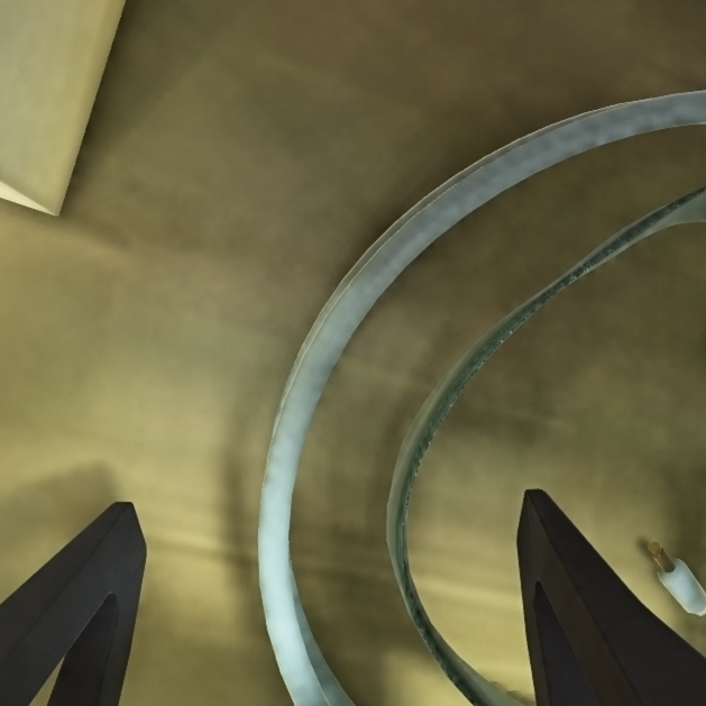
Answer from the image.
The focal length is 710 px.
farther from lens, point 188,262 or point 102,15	Point 188,262.
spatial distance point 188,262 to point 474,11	0.088 meters.
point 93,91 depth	0.144 meters.
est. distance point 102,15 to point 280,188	0.047 meters.
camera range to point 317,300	0.162 meters.
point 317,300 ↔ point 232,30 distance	0.060 meters.
